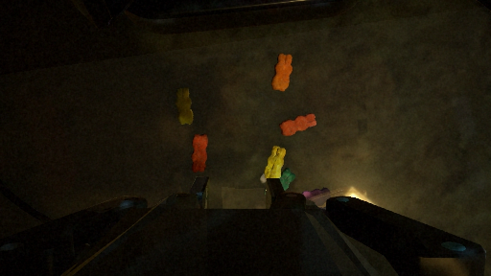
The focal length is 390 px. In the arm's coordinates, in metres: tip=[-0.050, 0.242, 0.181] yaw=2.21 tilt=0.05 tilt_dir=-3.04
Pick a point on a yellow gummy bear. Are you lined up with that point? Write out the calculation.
Yellow gummy bear: at (185, 103)
Going straight down, the gripper lands at: (237, 163)
Offset right in the picture: about -0.041 m
Offset up in the picture: about 0.049 m
Picture right, in the arm's axes = (cos(yaw), sin(yaw)) = (cos(2.21), sin(2.21)) = (-0.597, 0.803)
Picture up, in the arm's axes = (-sin(yaw), cos(yaw)) = (-0.803, -0.597)
Move = offset right * picture right + offset up * picture up = -0.041 * (-0.597, 0.803) + 0.049 * (-0.803, -0.597) = (-0.015, -0.062) m
Goal = tip + move = (-0.050, 0.242) + (-0.015, -0.062) = (-0.065, 0.180) m
Distance to move = sqrt((-0.015)^2 + (-0.062)^2) = 0.064 m
Lined up (within 0.02 m)? 0.064 >= 0.02, so no
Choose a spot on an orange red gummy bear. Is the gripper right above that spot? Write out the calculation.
Orange red gummy bear: at (198, 162)
Going straight down, the gripper lands at: (237, 163)
Offset right in the picture: about -0.032 m
Offset up in the picture: about 0.002 m
Picture right, in the arm's axes = (cos(yaw), sin(yaw)) = (cos(2.21), sin(2.21)) = (-0.597, 0.803)
Picture up, in the arm's axes = (-sin(yaw), cos(yaw)) = (-0.803, -0.597)
Move = offset right * picture right + offset up * picture up = -0.032 * (-0.597, 0.803) + 0.002 * (-0.803, -0.597) = (0.017, -0.027) m
Goal = tip + move = (-0.050, 0.242) + (0.017, -0.027) = (-0.033, 0.215) m
Distance to move = sqrt(0.017^2 + (-0.027)^2) = 0.032 m
Lined up (within 0.02 m)? 0.032 >= 0.02, so no
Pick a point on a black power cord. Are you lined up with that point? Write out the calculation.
Black power cord: at (37, 214)
Going straight down, the gripper lands at: (237, 163)
Offset right in the picture: about -0.159 m
Offset up in the picture: about -0.040 m
Picture right, in the arm's axes = (cos(yaw), sin(yaw)) = (cos(2.21), sin(2.21)) = (-0.597, 0.803)
Picture up, in the arm's axes = (-sin(yaw), cos(yaw)) = (-0.803, -0.597)
Move = offset right * picture right + offset up * picture up = -0.159 * (-0.597, 0.803) + (-0.040) * (-0.803, -0.597) = (0.127, -0.104) m
Goal = tip + move = (-0.050, 0.242) + (0.127, -0.104) = (0.077, 0.138) m
Distance to move = sqrt(0.127^2 + (-0.104)^2) = 0.164 m
Lined up (within 0.02 m)? 0.164 >= 0.02, so no
